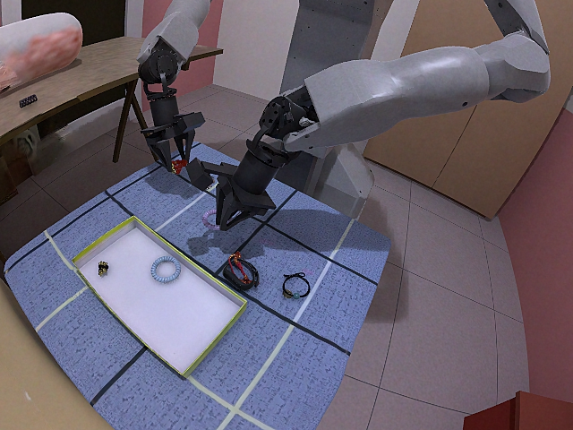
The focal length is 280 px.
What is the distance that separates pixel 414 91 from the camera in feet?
1.095

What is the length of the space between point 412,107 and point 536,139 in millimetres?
1728

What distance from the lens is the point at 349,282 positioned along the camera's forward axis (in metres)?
0.529

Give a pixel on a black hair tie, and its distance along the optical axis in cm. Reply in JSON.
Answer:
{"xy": [286, 294], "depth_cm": 48.3}

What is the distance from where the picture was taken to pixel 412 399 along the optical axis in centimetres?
79.2

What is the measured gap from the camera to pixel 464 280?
1.272m

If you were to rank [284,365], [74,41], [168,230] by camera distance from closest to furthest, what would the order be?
[284,365]
[168,230]
[74,41]

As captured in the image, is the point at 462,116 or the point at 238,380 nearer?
the point at 238,380

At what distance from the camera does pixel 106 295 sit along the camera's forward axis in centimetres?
39.8

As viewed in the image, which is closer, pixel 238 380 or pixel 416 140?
pixel 238 380

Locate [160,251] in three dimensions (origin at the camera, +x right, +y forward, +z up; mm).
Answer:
(-234, 490, -68)

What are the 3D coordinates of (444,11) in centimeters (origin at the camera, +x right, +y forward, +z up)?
(89.1, 113.3, 114.8)

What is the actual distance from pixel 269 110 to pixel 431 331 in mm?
1106

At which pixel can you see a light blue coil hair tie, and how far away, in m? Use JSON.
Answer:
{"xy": [155, 266], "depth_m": 0.455}

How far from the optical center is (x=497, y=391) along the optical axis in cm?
81.5

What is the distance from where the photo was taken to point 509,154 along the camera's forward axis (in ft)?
4.652

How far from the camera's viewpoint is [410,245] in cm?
138.9

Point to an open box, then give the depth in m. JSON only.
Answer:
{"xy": [194, 307], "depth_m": 0.427}

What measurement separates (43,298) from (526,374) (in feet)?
5.920

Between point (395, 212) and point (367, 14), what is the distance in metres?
1.238
